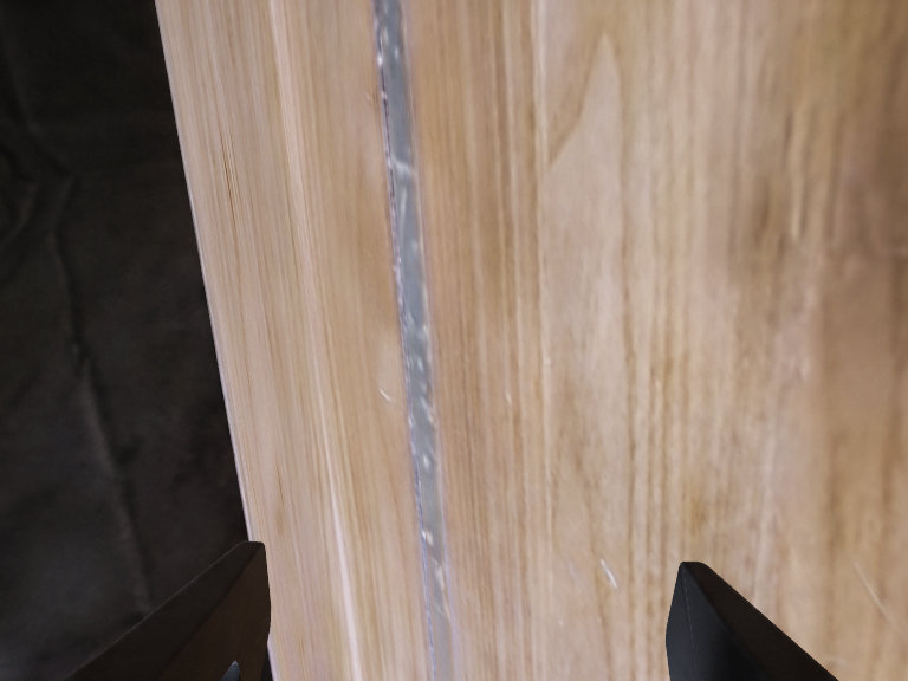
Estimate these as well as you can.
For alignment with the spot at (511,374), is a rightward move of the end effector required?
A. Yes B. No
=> A
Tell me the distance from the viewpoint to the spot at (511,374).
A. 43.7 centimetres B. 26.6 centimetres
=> B
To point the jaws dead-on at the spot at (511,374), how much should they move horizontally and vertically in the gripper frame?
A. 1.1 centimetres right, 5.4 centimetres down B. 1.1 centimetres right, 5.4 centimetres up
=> A
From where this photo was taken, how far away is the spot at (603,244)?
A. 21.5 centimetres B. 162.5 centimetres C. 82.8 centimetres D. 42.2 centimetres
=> A
